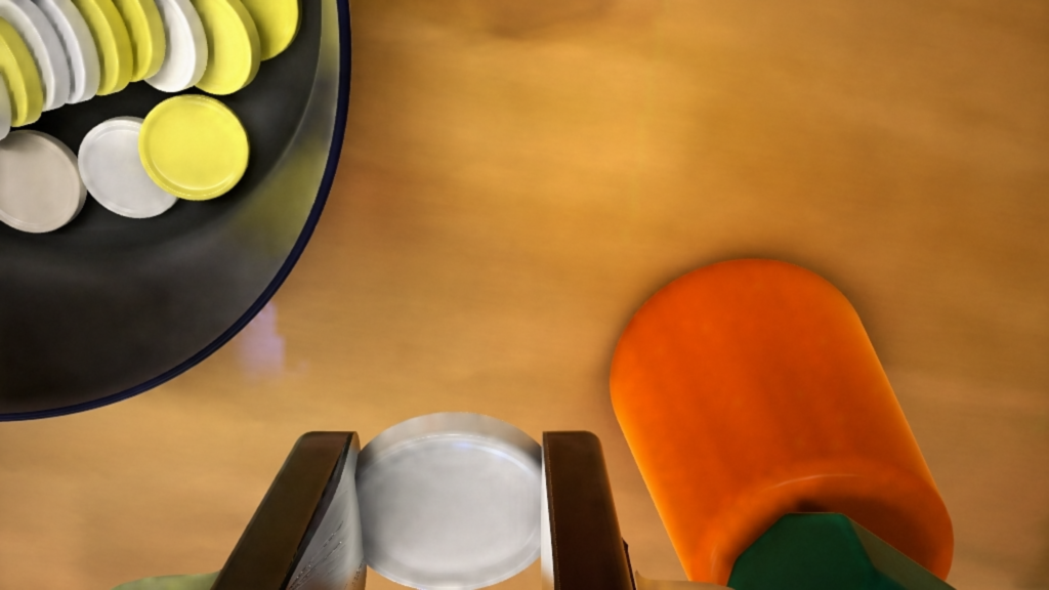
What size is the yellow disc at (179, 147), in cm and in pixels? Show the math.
Real span ≈ 2.7 cm
Endpoints: (138, 147), (249, 147)
Span in the image = 249 - 138 = 111 px
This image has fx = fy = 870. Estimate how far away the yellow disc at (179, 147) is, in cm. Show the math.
Depth = focal length · real span / span in the image = 870 · 2.7 / 111 = 21.2 cm
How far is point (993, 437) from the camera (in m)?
0.27
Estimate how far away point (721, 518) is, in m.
0.18
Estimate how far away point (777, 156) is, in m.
0.23
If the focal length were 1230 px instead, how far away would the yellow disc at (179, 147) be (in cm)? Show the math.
Depth = focal length · real span / span in the image = 1230 · 2.7 / 111 = 29.9 cm
